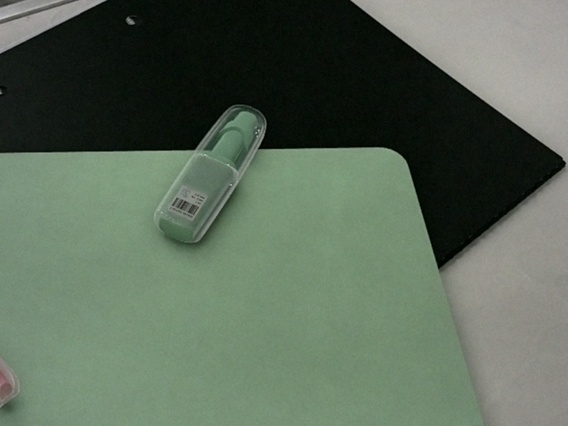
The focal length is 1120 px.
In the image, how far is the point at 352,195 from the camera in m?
0.550

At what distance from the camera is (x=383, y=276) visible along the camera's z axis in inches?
20.48

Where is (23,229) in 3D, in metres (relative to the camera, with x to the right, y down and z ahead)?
(-0.118, 0.007, 0.509)

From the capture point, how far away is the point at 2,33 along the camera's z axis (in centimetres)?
62.0

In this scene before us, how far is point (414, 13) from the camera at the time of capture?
66.5cm

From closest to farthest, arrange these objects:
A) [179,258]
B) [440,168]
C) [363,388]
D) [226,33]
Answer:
[363,388] → [179,258] → [440,168] → [226,33]

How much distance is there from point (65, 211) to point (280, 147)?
11.6 centimetres

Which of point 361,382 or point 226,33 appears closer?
point 361,382

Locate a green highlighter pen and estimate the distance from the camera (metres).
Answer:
[190, 206], 0.513 metres

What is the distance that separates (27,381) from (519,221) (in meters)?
0.254

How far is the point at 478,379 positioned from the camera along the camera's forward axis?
49.8 centimetres

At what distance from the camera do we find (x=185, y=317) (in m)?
0.490

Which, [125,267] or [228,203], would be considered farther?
[228,203]

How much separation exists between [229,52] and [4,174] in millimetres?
146

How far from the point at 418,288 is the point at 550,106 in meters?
0.164

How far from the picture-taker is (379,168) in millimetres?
564

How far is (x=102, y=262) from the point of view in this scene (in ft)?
1.651

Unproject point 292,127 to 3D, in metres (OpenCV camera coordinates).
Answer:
(0.004, -0.044, 0.579)
